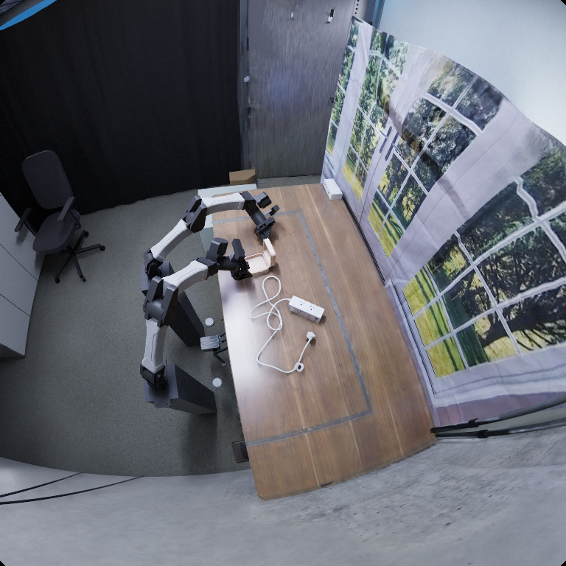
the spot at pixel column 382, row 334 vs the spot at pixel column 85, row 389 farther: The spot at pixel column 85, row 389
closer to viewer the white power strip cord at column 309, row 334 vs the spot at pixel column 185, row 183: The white power strip cord at column 309, row 334
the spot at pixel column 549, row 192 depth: 39 centimeters
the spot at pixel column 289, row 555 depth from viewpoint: 34 centimeters
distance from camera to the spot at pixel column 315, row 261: 126 centimeters
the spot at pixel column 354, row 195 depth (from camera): 132 centimeters
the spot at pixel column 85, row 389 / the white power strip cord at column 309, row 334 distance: 186 centimeters
